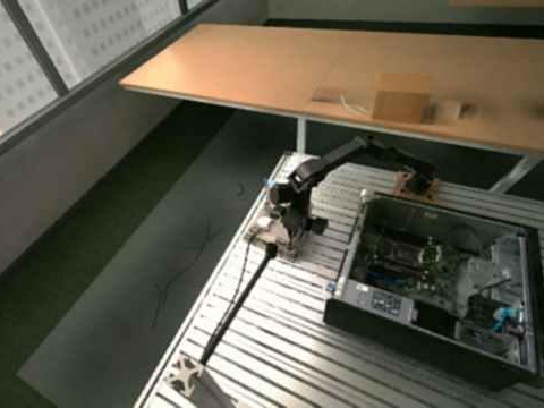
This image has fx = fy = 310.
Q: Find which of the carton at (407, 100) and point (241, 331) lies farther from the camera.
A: The carton at (407, 100)
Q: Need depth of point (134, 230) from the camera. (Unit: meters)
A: 2.27 meters
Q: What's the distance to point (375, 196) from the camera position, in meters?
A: 1.04 meters
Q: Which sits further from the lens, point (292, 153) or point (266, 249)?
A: Point (292, 153)
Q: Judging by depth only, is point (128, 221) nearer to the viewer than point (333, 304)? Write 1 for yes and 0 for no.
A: 0
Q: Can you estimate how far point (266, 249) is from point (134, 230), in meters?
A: 2.01 meters
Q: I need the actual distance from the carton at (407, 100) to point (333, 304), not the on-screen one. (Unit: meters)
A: 1.21 meters
